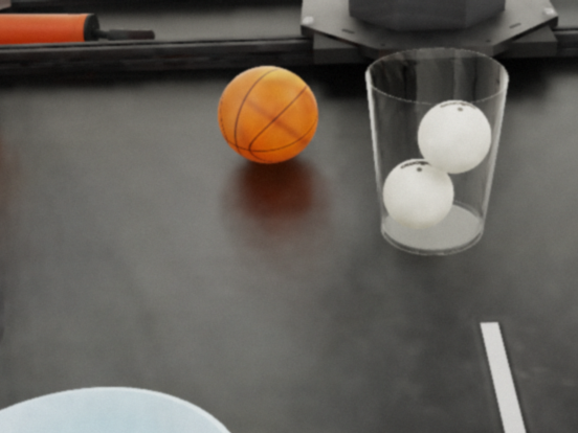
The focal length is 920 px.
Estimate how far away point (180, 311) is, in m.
0.473
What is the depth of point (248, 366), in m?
0.435
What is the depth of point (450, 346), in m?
0.442
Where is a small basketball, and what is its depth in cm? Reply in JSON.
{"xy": [266, 107], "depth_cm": 56.4}
